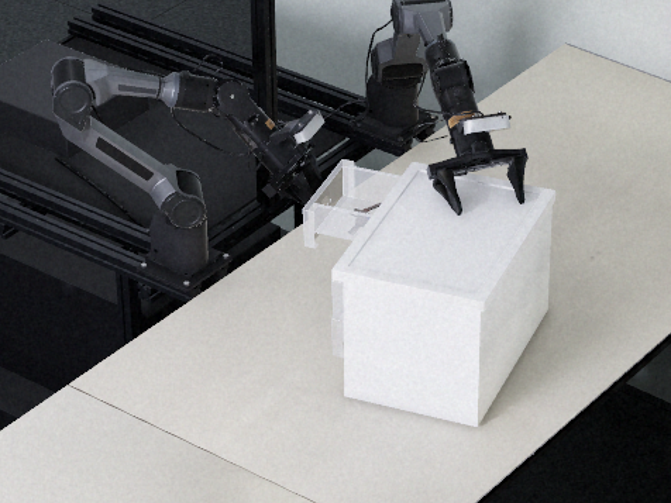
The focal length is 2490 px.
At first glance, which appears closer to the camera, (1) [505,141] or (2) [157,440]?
(2) [157,440]

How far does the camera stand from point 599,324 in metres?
4.107

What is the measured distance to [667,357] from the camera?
512.7 cm

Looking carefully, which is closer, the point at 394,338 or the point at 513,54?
the point at 394,338

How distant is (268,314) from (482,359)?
468mm

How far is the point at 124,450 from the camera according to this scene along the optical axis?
12.587ft

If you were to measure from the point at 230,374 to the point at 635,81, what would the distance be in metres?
1.211

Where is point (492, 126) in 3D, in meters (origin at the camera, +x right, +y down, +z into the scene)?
(0.248, -0.198, 3.940)

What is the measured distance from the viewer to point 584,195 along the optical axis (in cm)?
444.9

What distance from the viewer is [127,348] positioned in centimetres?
406.5

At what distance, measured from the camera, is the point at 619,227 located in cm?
435.7

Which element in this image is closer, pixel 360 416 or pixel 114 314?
pixel 360 416

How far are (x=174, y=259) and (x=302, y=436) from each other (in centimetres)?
47.6

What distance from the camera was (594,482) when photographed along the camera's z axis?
4.961 meters

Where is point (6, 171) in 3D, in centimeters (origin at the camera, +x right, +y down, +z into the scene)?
(-59.3, -14.5, 450.1)

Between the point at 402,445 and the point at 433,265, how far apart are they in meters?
0.282

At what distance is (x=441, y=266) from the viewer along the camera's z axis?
383.4 centimetres
